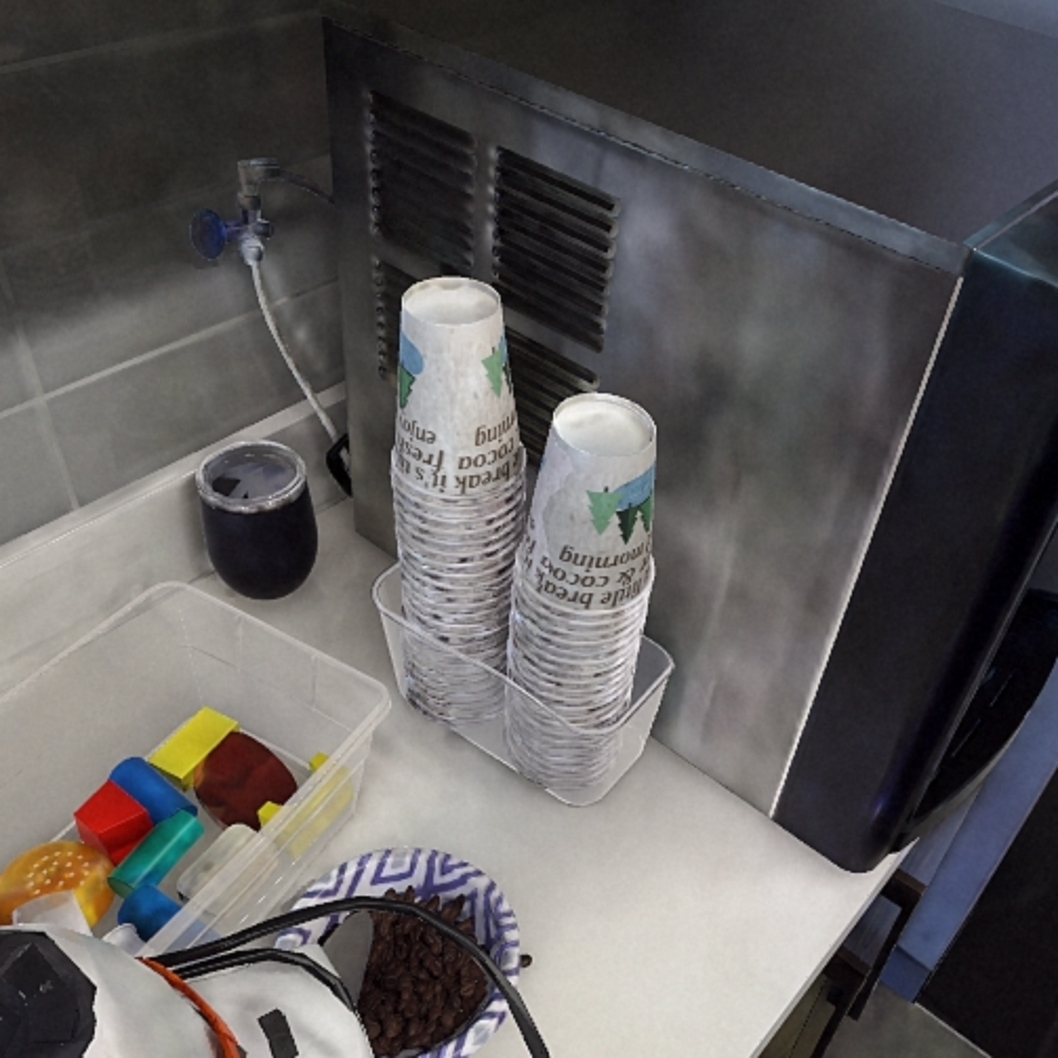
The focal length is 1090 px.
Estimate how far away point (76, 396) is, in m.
0.772
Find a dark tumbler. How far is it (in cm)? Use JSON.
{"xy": [255, 550], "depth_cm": 85.7}
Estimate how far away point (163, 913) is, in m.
0.673
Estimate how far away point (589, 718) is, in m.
0.750
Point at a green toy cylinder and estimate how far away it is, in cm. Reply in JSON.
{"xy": [133, 876], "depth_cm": 69.3}
